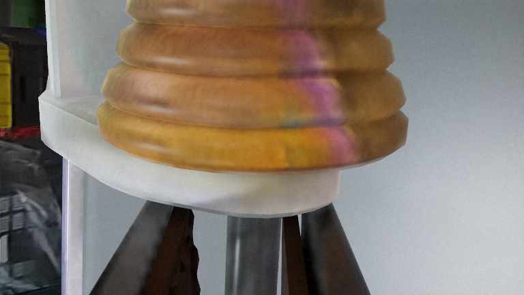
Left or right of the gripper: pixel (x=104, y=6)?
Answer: Left
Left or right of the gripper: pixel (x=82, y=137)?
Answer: Left
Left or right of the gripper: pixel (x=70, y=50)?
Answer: Left
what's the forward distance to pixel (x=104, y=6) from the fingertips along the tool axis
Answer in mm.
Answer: 23 mm
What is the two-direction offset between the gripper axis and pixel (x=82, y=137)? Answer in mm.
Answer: Left: 23 mm and up: 20 mm
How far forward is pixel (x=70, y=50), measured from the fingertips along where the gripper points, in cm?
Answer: 2.0 cm
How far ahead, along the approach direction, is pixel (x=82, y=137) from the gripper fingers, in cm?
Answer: 0.6 cm
